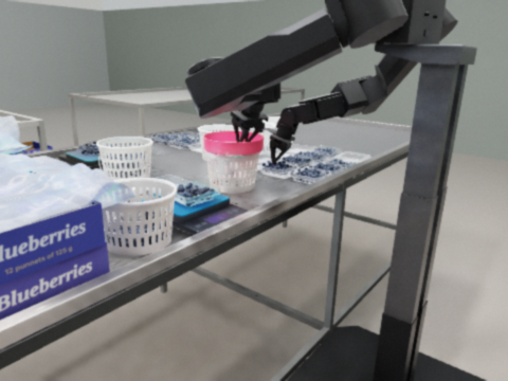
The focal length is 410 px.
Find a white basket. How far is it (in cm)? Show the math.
Pixel: (219, 163)
Opposite edges: (208, 171), (256, 173)
Span in the image = √((256 − 208)² + (173 − 171)²) = 48 px
Actual span ≈ 14.7 cm
Depth = focal length × actual span / span in the image = 410 × 14.7 / 48 = 125.6 cm
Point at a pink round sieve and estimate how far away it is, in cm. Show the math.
Pixel: (233, 147)
Opposite edges: (203, 143), (263, 143)
Span in the image = 263 − 203 = 60 px
Actual span ≈ 18.3 cm
Depth = focal length × actual span / span in the image = 410 × 18.3 / 60 = 125.0 cm
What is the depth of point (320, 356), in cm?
144.8
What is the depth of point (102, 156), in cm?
130.7
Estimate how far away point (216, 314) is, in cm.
208.0
